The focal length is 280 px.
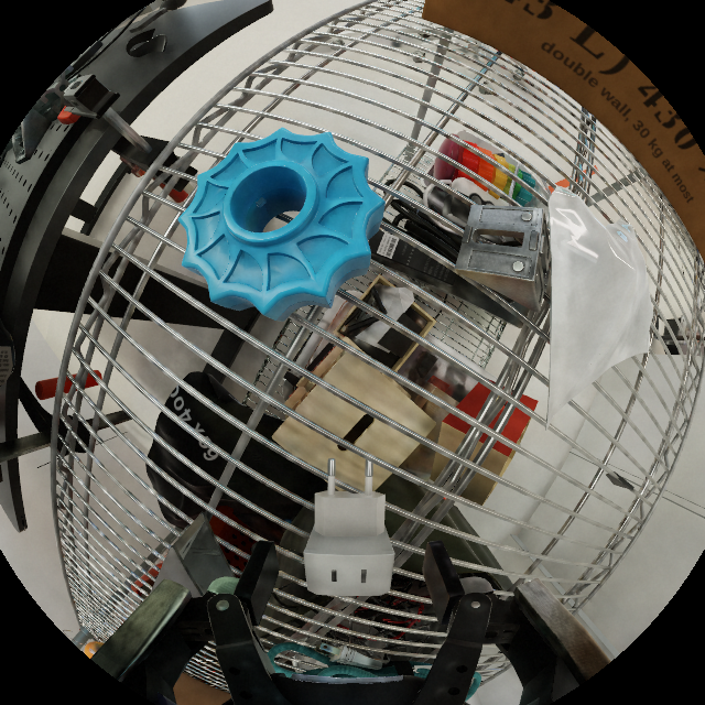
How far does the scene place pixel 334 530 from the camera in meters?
0.114

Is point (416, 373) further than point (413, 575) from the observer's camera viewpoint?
Yes

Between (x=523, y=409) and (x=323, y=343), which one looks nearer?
(x=523, y=409)

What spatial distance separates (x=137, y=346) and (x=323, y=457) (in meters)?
0.256

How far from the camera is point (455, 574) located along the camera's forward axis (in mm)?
78

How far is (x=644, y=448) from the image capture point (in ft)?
1.628

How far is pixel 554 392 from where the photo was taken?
10.2 cm

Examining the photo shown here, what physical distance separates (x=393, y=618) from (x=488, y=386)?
52.2cm

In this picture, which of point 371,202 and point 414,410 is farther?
point 414,410

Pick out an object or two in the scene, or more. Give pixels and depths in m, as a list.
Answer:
- white plastic bag [616,332]: 0.092 m
- grey metal bracket [507,278]: 0.104 m
- white power adapter [349,521]: 0.115 m
- blue round ring [232,230]: 0.084 m

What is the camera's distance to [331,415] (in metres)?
0.326

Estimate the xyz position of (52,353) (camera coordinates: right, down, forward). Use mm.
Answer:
(-1497, 3, 801)

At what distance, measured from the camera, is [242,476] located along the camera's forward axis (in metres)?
0.442

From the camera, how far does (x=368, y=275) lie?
819 mm

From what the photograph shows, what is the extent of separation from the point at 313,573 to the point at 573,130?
190.2cm

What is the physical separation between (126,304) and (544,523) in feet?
4.469

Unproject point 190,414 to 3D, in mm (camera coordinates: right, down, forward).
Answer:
(-268, 103, 397)

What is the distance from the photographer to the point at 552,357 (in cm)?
9.8
